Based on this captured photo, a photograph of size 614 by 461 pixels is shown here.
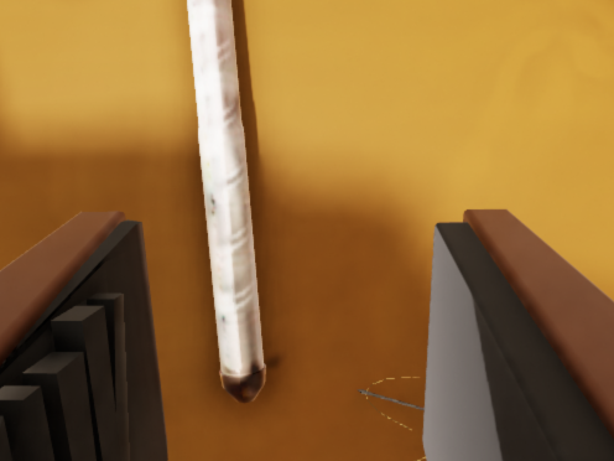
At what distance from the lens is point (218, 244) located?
0.465ft

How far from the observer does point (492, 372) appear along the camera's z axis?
0.137 feet

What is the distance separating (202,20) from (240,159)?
2.9 cm

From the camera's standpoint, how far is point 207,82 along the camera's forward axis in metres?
0.136

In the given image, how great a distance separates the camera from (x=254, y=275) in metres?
0.146

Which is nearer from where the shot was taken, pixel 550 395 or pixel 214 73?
pixel 550 395

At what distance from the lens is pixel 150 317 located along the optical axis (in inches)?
2.51

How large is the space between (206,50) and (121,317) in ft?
0.314

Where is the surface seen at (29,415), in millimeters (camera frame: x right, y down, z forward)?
(-14, 10, 35)

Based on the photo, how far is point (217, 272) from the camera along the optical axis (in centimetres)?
14.4

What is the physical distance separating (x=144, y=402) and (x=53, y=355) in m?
0.022

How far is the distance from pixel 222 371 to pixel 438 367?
9.6 cm

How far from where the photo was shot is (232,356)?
146mm

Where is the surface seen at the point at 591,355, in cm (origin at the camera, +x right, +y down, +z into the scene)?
(1.6, 0.7, 3.7)

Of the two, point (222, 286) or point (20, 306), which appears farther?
point (222, 286)

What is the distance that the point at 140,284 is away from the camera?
61mm

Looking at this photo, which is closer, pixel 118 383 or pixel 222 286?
pixel 118 383

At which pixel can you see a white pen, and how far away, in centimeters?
(213,115), 13.7 centimeters
